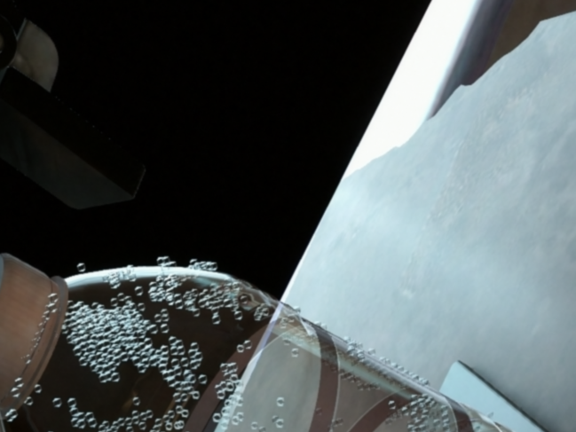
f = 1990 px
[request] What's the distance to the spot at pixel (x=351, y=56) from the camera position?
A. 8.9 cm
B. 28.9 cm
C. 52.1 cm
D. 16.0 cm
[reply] C
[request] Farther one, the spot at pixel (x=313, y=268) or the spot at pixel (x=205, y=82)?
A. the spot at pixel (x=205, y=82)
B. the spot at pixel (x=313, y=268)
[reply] B
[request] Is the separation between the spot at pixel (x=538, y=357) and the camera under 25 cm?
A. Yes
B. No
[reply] B
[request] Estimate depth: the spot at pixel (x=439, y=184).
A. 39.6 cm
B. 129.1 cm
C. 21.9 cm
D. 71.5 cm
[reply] D
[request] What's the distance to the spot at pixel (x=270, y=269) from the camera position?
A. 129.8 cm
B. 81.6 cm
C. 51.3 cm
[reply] C
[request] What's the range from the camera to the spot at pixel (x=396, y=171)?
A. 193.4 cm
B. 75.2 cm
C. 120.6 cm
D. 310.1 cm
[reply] B
